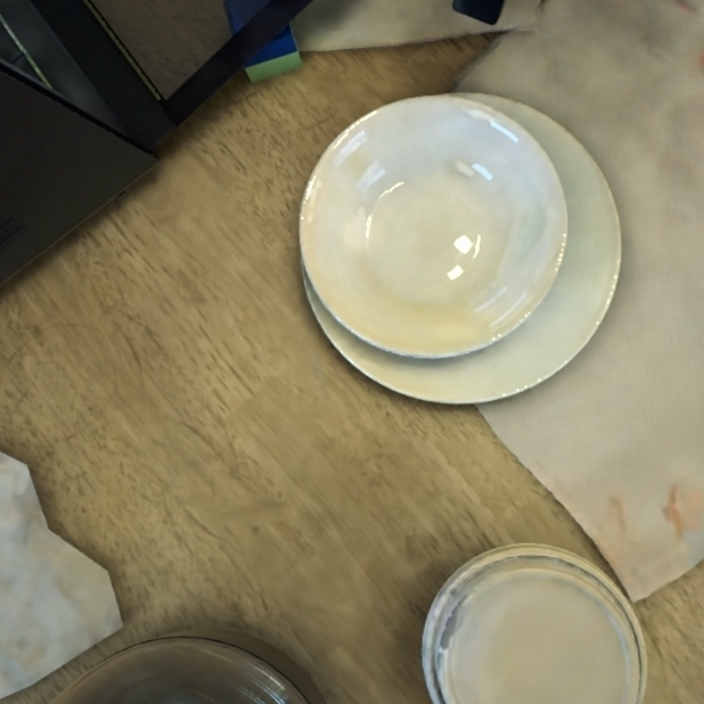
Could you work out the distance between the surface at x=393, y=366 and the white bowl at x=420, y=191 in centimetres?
9.9 centimeters
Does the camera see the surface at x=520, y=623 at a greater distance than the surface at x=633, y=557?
No
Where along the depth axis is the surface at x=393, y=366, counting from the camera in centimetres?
44.7 centimeters
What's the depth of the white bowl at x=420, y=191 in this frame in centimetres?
45.9 centimeters
